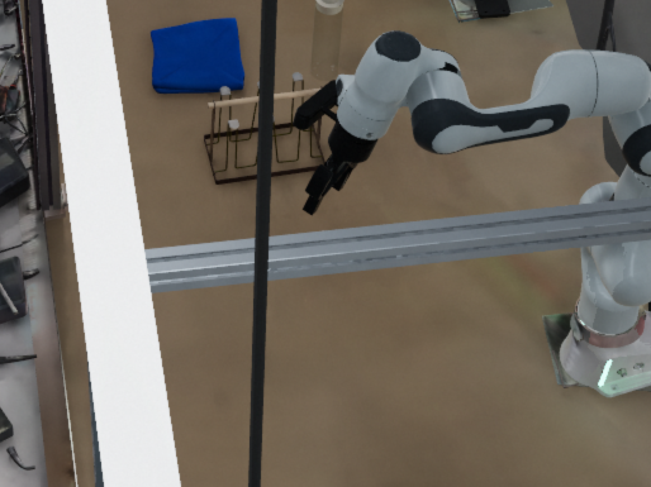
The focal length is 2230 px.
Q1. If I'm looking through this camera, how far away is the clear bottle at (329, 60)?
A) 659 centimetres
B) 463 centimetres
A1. B)

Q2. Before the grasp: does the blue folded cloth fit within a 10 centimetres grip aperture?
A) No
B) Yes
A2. A)

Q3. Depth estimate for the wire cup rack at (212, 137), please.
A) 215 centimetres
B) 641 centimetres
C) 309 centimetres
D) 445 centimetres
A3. D)

